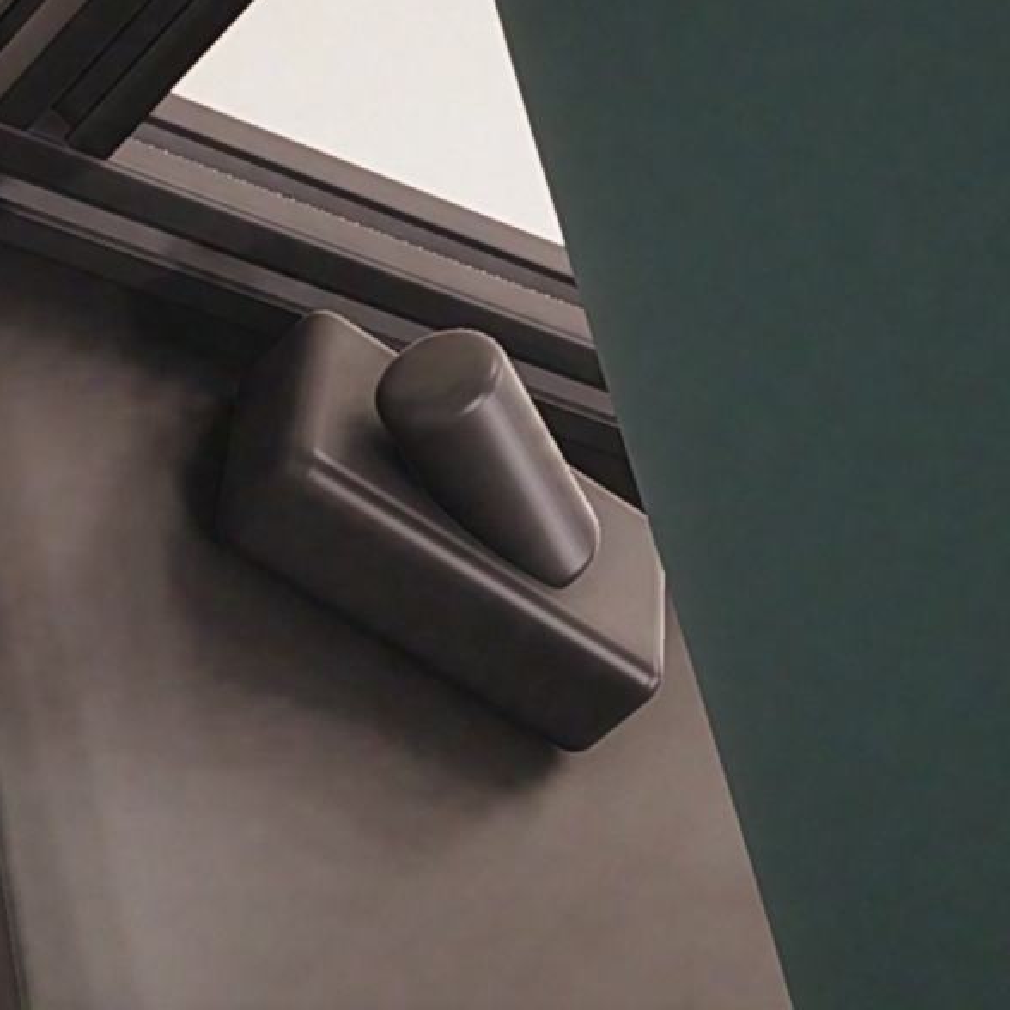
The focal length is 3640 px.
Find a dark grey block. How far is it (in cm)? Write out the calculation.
Position in the image: (445, 565)
Endpoints: (245, 373), (663, 626)
Size in the image = sqrt((663 - 245)**2 + (626 - 373)**2) = 489 px
True size ~ 6.6 cm
Depth = focal length * true size / size in the image = 3640 * 6.6 / 489 = 49.1 cm
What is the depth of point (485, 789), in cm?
47.9
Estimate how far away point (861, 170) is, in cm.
37.9
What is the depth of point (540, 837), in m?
0.48
